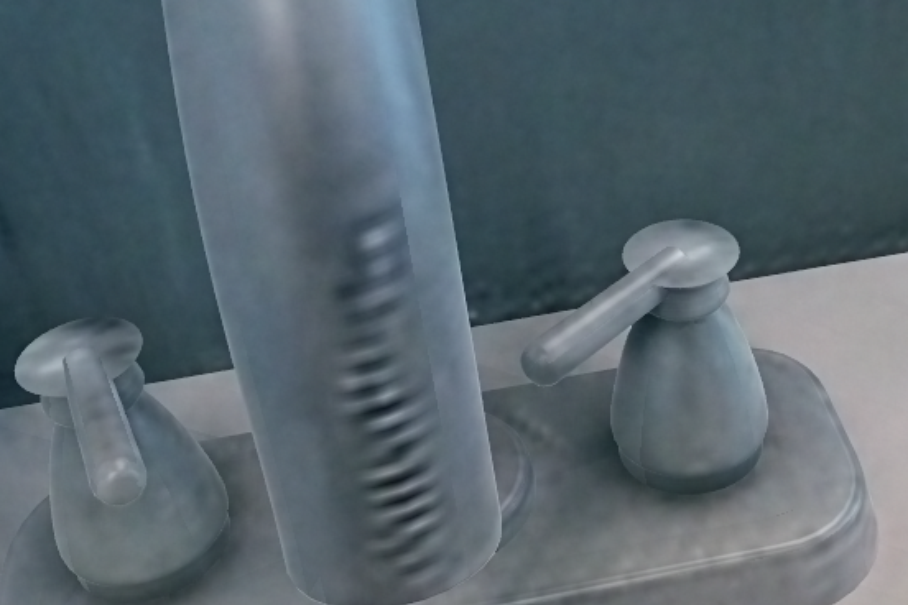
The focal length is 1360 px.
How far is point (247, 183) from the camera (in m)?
0.102
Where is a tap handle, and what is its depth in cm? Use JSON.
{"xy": [683, 392], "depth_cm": 22.7}
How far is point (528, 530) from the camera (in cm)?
23.5
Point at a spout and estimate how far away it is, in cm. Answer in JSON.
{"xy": [387, 293], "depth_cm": 10.6}
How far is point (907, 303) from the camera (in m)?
0.300
